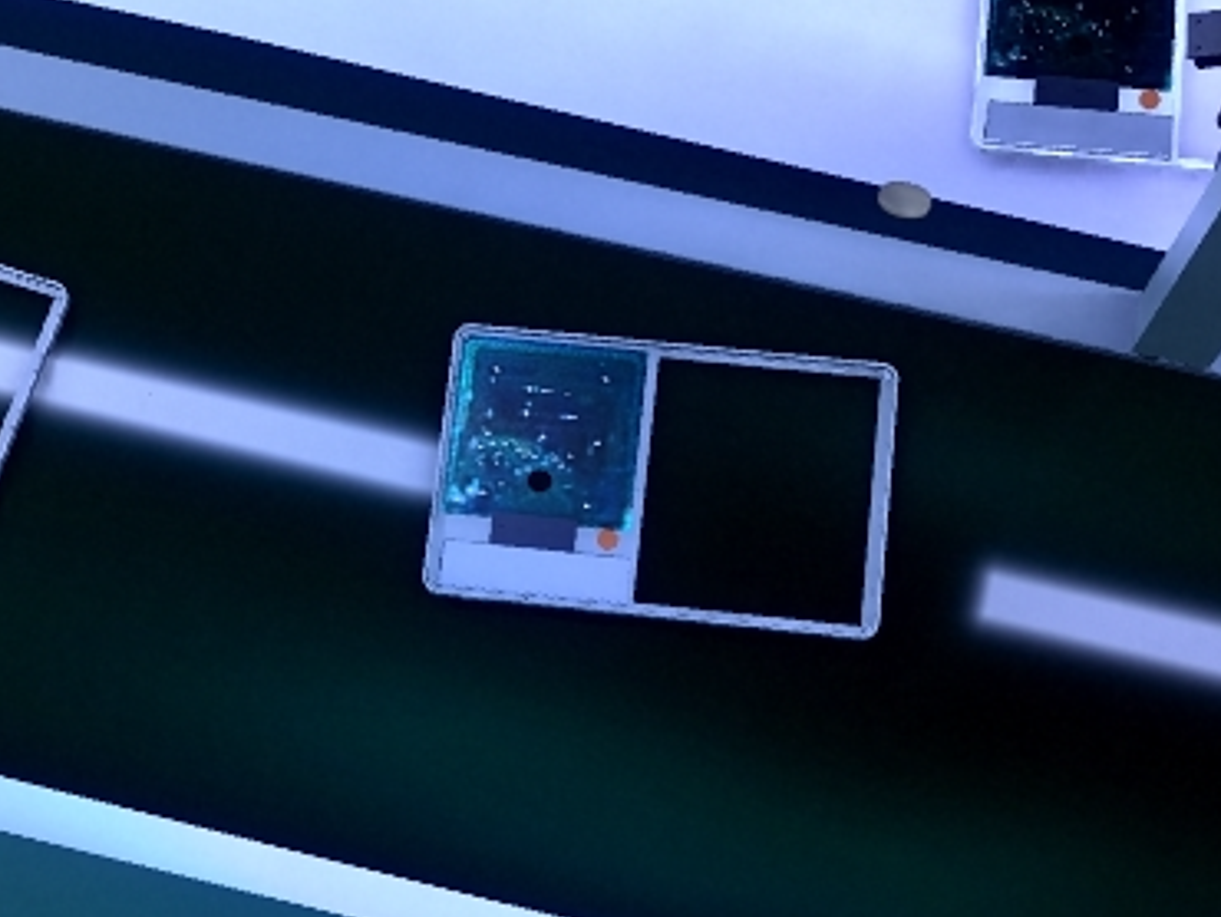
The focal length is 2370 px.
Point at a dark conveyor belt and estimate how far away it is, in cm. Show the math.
Position in the image: (780, 826)
Endpoints: (336, 860), (477, 218)
Span in pixels = √((477 - 336)² + (860 - 218)²) = 657 px
True span ≈ 40.7 cm
Depth = focal length × true span / span in pixels = 2370 × 40.7 / 657 = 146.8 cm
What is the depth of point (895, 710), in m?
1.377
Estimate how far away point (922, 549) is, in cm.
140.2
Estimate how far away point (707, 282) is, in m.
1.457
